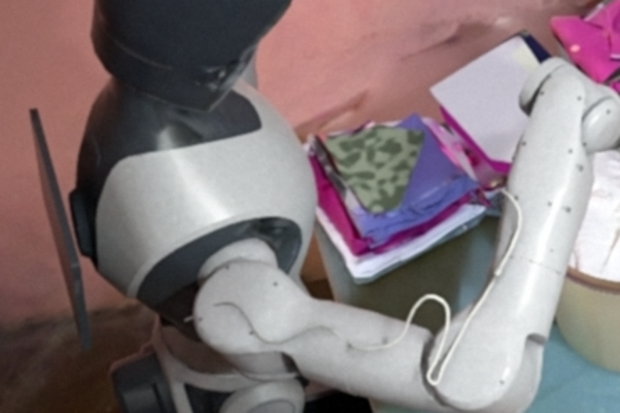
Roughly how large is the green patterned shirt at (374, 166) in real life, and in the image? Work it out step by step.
Actual span ~ 15.4 cm
Edge pixels: (327, 178), (418, 156)
Apparent span = sqrt((418 - 327)**2 + (178 - 156)**2) = 94 px
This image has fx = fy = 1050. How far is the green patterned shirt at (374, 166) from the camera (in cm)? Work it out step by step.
Depth = focal length * actual span / apparent span = 1050 * 15.4 / 94 = 172.0 cm
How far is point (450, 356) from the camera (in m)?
1.074
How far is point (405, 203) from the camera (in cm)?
169.6
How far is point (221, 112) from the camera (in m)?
1.253
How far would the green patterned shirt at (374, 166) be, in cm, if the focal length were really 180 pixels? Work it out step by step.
Depth = focal length * actual span / apparent span = 180 * 15.4 / 94 = 29.5 cm
